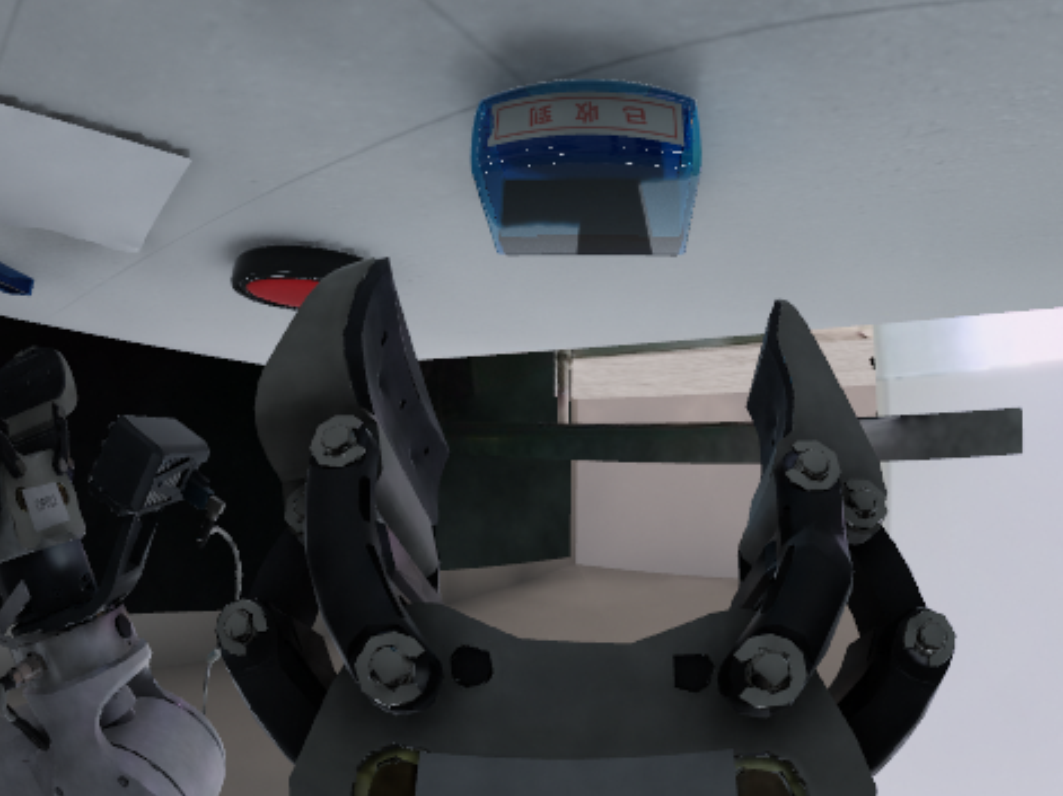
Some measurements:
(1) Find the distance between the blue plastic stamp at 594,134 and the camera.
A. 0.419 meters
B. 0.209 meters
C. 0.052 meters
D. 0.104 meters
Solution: D. 0.104 meters
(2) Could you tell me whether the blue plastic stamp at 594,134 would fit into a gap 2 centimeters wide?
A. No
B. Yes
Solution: A. No
